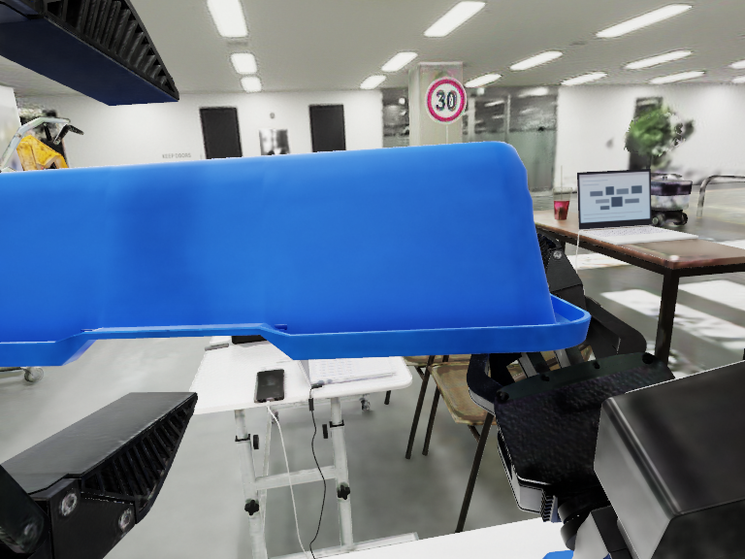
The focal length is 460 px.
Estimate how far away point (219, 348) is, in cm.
147.8
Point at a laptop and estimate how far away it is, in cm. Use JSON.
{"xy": [598, 206], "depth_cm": 175.8}
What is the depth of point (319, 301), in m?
0.179
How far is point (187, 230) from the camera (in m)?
0.185
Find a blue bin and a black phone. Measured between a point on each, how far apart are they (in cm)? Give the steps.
Blue bin: at (347, 288), depth ≈ 17.8 cm
Black phone: at (264, 393), depth ≈ 116.8 cm
Offset in the image plane ≈ 39.1 cm
Depth offset = 116.8 - 17.8 = 99.0 cm
Distance = sqrt(offset in the image plane^2 + depth offset^2) = sqrt(39.1^2 + 99.0^2) = 106.4 cm
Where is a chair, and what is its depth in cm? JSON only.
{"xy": [459, 393], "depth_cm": 168.5}
